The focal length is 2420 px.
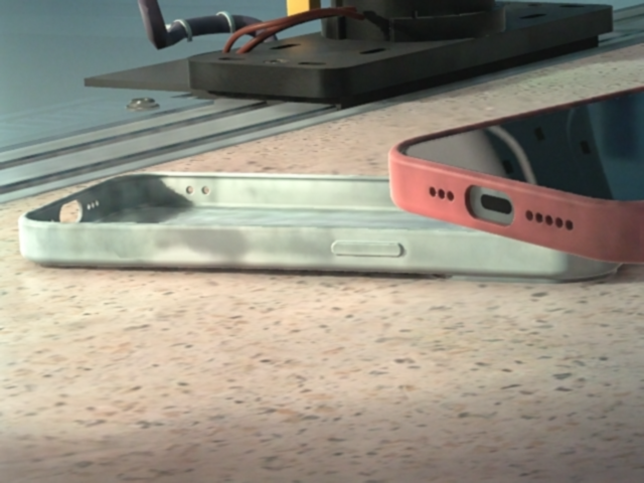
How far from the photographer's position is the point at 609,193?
1.320 feet

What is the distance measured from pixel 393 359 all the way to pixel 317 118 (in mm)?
331

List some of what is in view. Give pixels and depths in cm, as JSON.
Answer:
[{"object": "light blue phone case", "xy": [351, 221], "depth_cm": 61.5}, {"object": "red phone case", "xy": [608, 224], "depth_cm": 39.4}]

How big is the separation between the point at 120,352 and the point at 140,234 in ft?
0.262

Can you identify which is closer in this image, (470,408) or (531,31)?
(470,408)

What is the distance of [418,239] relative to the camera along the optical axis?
55.0 cm

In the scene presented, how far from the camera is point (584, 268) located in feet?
1.773

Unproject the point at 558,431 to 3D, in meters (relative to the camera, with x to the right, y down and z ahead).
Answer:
(0.042, 0.033, 0.426)

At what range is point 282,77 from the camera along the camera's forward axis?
0.834 metres

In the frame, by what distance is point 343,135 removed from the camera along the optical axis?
0.770m

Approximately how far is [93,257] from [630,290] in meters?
0.131

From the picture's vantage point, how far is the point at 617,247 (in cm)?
39.4

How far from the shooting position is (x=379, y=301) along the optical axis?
53.3cm

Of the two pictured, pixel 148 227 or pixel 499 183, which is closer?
pixel 499 183

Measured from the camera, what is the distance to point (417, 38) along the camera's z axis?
885mm

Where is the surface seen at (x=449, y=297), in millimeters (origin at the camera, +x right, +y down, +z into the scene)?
(28, 12, 534)

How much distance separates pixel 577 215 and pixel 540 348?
9.1 centimetres

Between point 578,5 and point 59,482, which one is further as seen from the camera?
point 578,5
